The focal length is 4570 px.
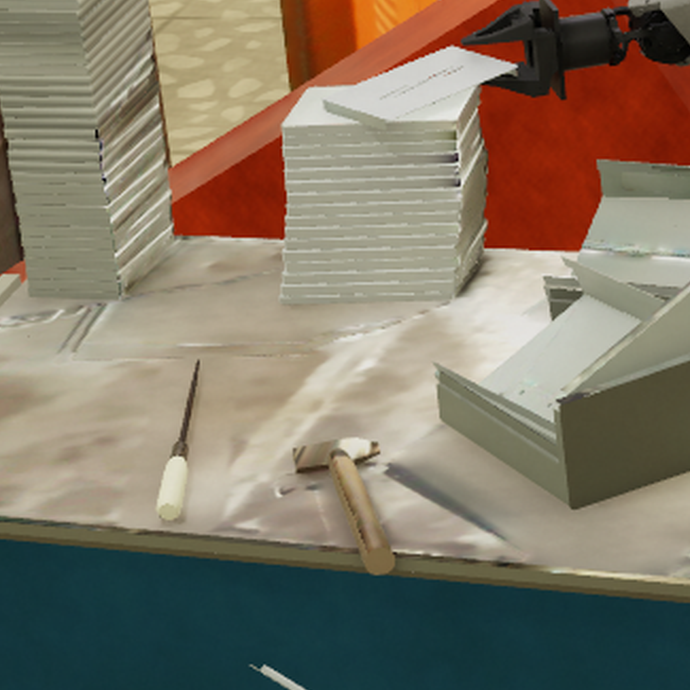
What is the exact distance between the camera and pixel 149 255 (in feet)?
16.353

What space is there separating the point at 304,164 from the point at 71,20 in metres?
0.288

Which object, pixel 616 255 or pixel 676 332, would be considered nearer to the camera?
pixel 676 332

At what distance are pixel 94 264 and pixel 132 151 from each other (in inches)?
5.10

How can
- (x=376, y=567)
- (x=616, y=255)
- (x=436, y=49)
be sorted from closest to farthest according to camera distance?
(x=376, y=567)
(x=616, y=255)
(x=436, y=49)

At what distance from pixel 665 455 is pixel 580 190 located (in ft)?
2.745

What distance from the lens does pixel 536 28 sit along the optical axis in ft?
15.992

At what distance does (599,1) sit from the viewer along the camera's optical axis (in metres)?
5.044

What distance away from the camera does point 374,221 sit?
480.6cm

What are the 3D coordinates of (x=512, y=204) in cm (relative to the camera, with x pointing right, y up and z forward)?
(19.0, 15.9, 517.6)

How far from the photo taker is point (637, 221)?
189.01 inches

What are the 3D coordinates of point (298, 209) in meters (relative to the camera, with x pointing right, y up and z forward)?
(-0.049, 0.143, 4.818)

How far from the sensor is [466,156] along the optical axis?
15.755ft

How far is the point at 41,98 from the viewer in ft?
15.889

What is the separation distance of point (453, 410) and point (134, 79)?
0.649 m

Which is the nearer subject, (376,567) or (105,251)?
(376,567)

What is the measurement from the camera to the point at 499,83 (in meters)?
4.885
